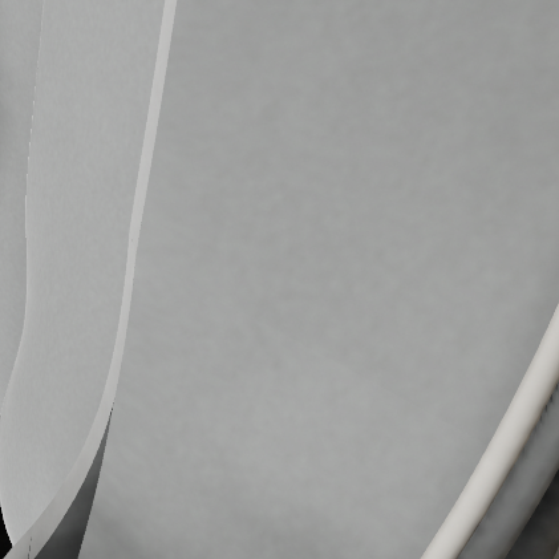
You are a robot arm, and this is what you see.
Calculate the distance from the spot at (545, 52) to the spot at (263, 515). Give it in centimeters.
5.8 cm
Calculate the distance from the spot at (37, 193) to the spot at (60, 145). Give it in centimeters.
2.1 cm
Calculate the distance from the spot at (294, 86) to the spot at (347, 113). Give it in centimeters.
0.7 cm
How far away from the viewer does the spot at (385, 462) sit (centimeters)?
9.1 cm
